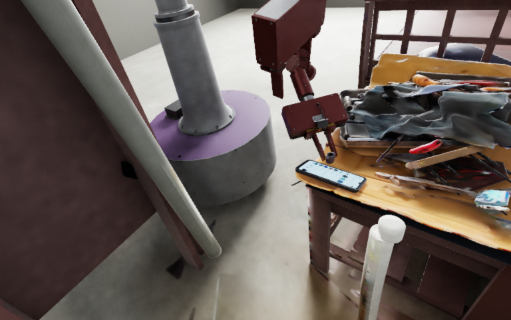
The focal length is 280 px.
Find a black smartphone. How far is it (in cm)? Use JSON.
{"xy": [315, 171], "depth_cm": 68.6}
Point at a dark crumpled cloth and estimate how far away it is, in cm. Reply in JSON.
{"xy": [460, 118], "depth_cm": 65.2}
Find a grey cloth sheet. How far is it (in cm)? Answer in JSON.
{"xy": [428, 89], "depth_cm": 77.0}
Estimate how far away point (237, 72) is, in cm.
243.3
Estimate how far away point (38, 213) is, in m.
0.602
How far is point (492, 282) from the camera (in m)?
0.557
